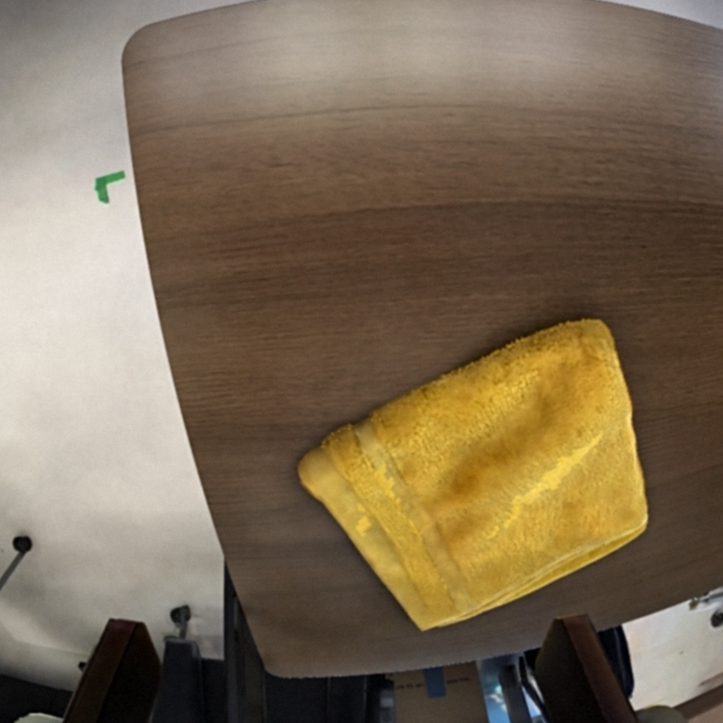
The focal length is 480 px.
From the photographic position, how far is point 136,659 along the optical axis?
7.6 centimetres

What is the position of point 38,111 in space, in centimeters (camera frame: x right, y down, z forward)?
(-68.7, -53.7, 75.5)

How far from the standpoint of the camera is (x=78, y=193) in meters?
0.831

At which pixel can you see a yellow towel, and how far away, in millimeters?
[508, 453], 225 millimeters

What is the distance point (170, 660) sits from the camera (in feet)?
3.359

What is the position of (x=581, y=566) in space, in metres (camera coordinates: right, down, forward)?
(0.152, 0.141, 0.284)

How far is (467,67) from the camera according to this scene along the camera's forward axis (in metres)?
0.184

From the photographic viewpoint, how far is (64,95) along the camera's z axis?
750 millimetres

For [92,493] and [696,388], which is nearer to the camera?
[696,388]

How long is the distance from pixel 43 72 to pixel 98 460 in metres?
0.935

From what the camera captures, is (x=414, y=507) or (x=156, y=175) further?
(x=414, y=507)

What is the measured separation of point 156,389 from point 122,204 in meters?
0.413

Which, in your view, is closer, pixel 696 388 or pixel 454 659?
pixel 696 388

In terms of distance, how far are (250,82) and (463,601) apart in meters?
0.307

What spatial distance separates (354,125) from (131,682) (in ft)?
0.692

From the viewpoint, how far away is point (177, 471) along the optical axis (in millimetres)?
1077

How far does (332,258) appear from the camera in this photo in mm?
213

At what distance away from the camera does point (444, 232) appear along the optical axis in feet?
0.693
